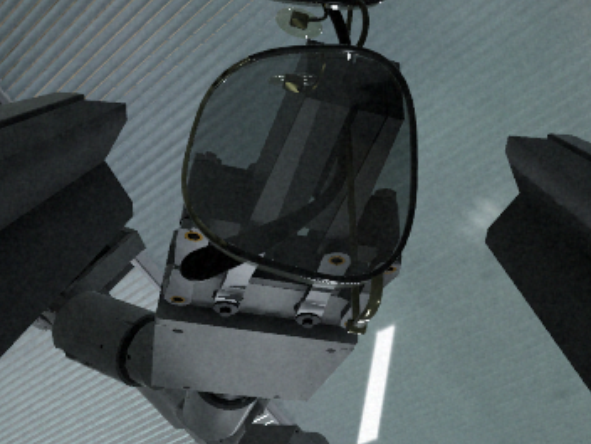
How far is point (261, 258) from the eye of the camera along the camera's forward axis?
3.92 inches

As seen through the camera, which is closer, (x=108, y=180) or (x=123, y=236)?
(x=108, y=180)

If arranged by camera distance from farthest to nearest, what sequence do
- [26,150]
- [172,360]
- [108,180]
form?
[172,360] → [108,180] → [26,150]

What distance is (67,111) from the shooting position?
8.6 cm

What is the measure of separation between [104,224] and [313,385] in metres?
0.22

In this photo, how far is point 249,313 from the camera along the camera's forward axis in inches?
9.22

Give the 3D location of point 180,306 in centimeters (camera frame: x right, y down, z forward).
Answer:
(-4.9, 3.6, 22.9)

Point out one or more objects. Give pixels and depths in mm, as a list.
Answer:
- thin metal framed glasses (301, 165): 107 mm

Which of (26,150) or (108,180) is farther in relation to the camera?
(108,180)

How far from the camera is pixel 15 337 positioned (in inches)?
2.53

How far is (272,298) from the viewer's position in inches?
8.73

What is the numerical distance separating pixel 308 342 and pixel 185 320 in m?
0.06

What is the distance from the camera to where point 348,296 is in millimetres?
222

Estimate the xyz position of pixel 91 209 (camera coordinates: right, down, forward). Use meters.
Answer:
(-0.033, -0.002, 0.089)

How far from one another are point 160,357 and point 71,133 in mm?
203

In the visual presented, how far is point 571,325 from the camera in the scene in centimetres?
6.7

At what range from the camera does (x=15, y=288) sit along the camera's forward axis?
0.07m

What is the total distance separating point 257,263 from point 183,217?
0.273 feet
